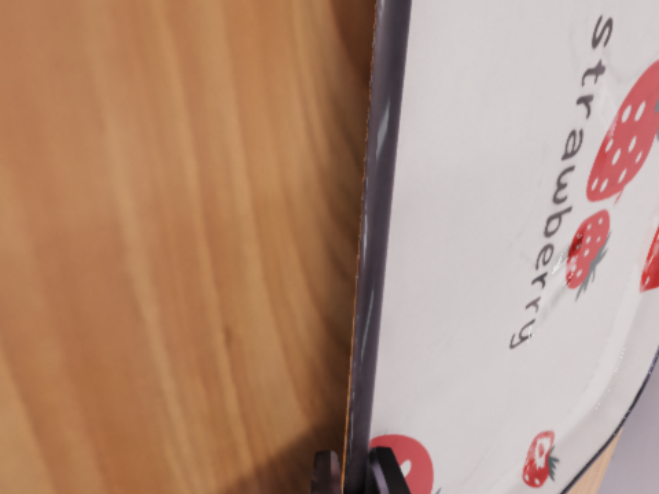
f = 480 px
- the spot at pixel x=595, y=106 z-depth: 16 cm
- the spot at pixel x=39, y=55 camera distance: 6 cm
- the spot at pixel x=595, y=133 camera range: 16 cm
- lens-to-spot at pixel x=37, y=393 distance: 7 cm
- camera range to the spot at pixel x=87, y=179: 7 cm
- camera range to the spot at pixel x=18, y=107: 6 cm
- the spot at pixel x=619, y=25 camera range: 15 cm
